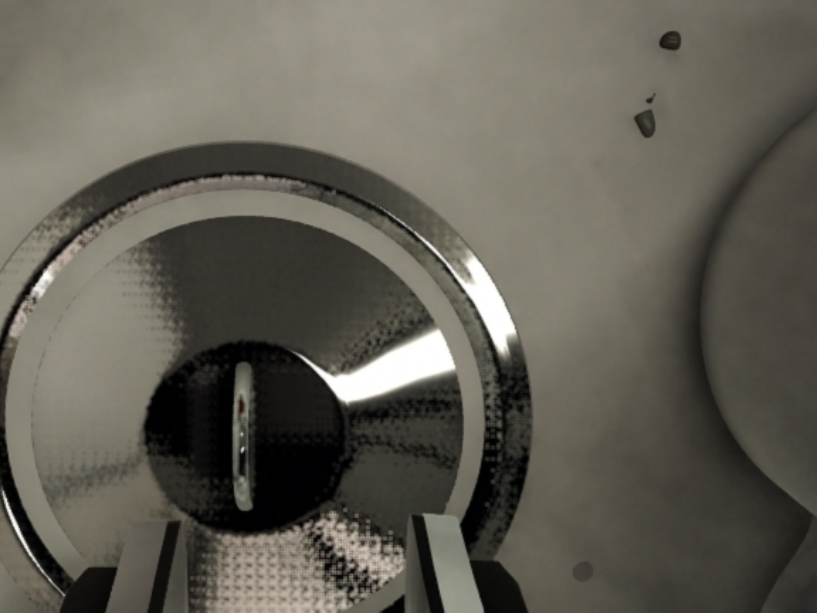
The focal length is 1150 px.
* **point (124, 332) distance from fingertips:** 0.053 metres
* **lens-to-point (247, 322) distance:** 0.190 metres
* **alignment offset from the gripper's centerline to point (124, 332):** 0.029 metres to the left, then 0.017 metres up
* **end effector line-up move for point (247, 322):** 0.008 metres to the left, then 0.020 metres up
